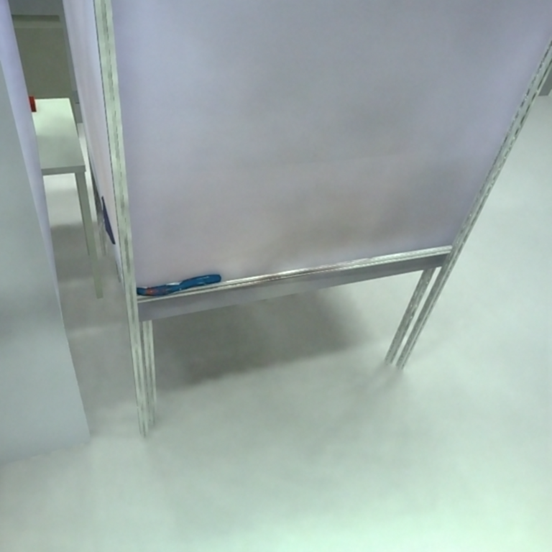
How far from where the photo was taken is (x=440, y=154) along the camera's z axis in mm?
1557

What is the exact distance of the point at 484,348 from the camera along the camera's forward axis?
2.578 metres

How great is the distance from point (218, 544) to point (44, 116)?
1863 millimetres

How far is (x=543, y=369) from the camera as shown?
2.525 m

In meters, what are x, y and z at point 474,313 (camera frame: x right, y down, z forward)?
(1.077, 0.205, 2.754)

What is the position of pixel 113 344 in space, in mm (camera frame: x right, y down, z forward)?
(-736, 312, 2298)

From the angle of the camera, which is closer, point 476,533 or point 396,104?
point 396,104

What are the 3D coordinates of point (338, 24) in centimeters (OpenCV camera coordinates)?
(14.1, -57.2, 115.0)

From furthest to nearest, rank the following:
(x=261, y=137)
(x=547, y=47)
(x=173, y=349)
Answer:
(x=173, y=349) > (x=547, y=47) > (x=261, y=137)

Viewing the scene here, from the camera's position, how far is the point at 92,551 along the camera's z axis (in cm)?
167.9

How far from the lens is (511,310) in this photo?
280.9cm

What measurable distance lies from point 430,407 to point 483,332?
0.630 meters

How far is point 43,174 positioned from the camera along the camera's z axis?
1.932 metres

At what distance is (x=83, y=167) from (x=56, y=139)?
0.231 meters

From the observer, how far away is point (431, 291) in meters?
2.072

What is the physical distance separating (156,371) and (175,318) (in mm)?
320

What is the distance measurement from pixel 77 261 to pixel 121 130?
5.600ft

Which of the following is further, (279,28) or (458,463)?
(458,463)

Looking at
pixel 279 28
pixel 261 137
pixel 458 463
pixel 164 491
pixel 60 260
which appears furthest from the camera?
pixel 60 260

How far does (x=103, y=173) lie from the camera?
5.250ft

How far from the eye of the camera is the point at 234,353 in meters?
2.351

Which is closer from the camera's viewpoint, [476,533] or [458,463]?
[476,533]

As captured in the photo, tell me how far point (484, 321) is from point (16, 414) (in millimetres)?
2250
